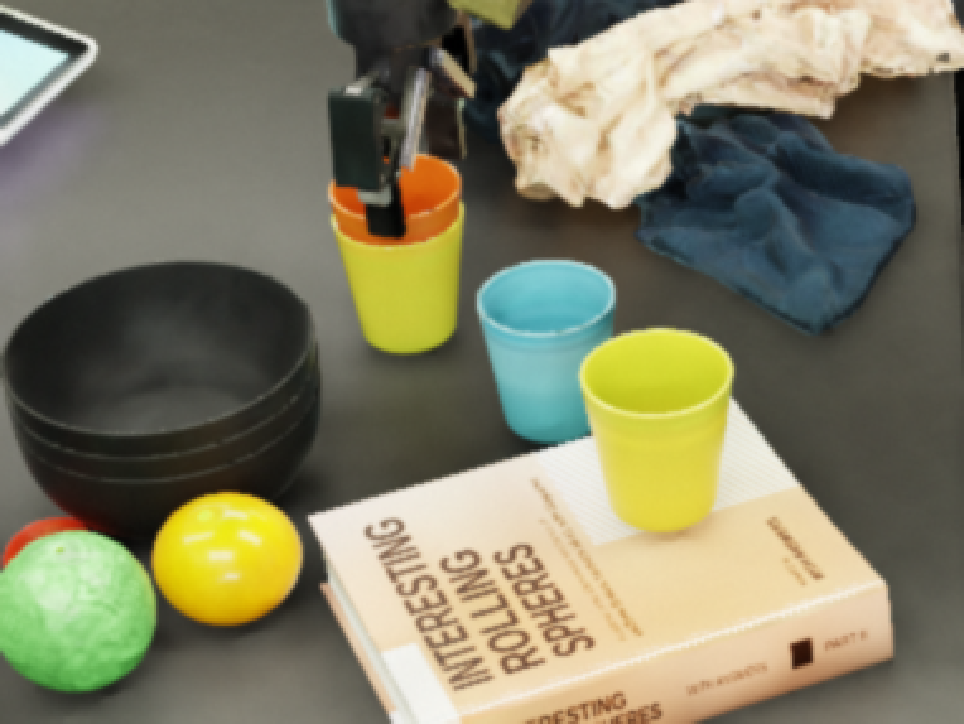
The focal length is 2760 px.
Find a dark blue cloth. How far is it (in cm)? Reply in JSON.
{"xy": [786, 177], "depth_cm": 175.1}
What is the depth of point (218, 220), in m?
1.797
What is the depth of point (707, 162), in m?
1.778
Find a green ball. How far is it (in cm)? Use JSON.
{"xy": [76, 621], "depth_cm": 136.6}
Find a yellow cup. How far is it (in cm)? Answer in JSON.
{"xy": [637, 435], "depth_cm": 137.5}
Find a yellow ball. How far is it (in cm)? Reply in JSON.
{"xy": [241, 538], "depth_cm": 141.6}
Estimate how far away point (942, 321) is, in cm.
165.8
